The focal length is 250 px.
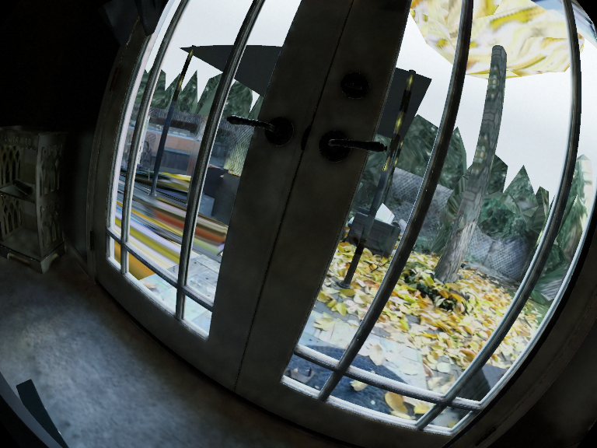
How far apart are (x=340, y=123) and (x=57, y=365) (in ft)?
3.959

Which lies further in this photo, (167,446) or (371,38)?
(167,446)

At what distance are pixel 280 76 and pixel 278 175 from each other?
0.783 ft

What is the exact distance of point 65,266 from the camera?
939mm

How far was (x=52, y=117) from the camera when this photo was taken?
1049 mm

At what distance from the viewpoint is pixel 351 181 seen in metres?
0.495

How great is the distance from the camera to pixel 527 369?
0.395 meters

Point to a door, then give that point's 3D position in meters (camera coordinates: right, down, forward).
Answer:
(217,134), at (-0.213, -0.233, 0.593)

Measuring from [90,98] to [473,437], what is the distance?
2.175 meters

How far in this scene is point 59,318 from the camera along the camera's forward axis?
0.651 metres

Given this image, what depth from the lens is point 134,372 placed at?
0.654 meters

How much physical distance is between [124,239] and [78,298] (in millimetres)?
480

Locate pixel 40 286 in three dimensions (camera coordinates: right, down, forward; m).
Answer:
(-1.296, 0.314, 0.711)

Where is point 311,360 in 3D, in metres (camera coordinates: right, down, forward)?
(0.035, 0.371, 0.599)

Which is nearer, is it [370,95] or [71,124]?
[370,95]

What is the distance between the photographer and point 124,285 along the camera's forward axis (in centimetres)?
85.0

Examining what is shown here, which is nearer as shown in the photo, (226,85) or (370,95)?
(370,95)

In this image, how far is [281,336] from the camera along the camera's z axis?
61.5 cm

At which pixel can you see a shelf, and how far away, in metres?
(46, 201), 0.785 metres
